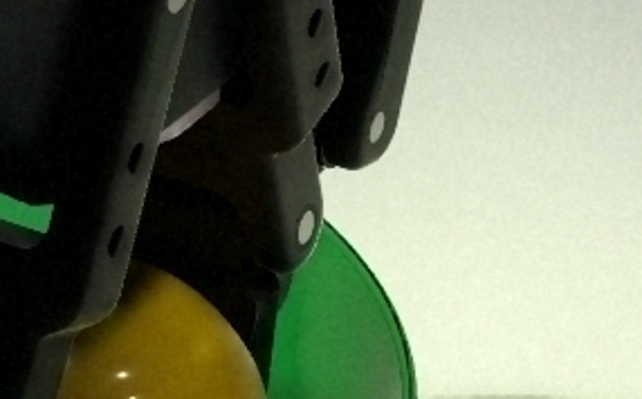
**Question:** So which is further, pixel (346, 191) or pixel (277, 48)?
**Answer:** pixel (346, 191)

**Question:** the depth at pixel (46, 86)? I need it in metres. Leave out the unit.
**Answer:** 0.318

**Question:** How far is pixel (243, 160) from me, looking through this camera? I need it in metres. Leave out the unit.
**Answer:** 0.373

